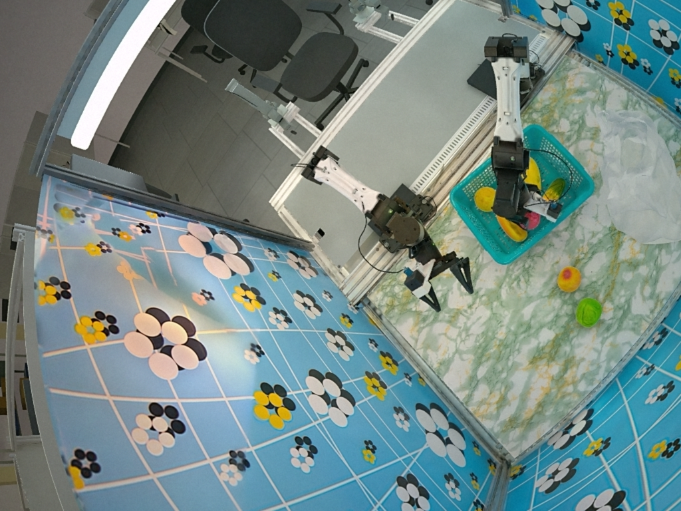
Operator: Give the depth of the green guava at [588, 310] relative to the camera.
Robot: Roughly 69.0 cm.
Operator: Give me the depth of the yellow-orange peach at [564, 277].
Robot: Roughly 74.5 cm.
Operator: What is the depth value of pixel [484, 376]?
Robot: Roughly 87.1 cm.
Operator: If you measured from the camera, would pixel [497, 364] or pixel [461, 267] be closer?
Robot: Pixel [461, 267].
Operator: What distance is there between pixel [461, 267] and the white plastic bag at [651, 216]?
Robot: Roughly 55.4 cm.
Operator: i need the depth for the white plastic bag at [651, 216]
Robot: Roughly 60.1 cm.
